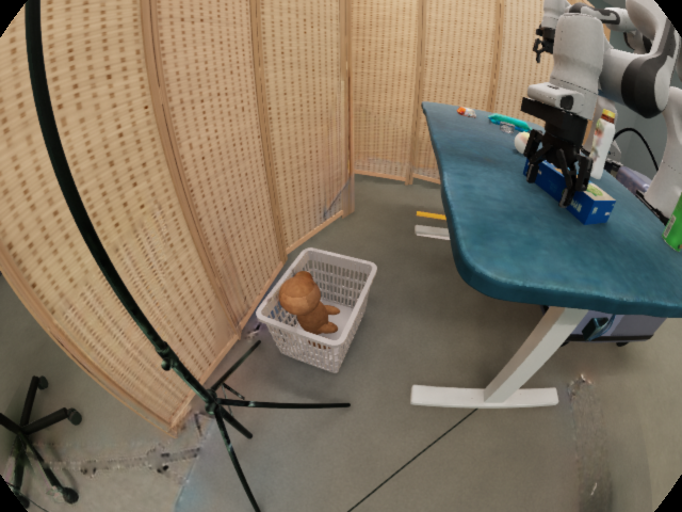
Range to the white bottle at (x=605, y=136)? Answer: 0.473 metres
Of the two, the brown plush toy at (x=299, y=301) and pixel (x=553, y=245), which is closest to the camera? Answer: pixel (x=553, y=245)
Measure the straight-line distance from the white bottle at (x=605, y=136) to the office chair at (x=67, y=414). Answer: 2.061 metres
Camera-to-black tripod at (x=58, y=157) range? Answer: 0.167 metres
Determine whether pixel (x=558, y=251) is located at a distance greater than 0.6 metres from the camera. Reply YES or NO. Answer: NO
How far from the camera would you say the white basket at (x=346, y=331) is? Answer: 0.785 metres
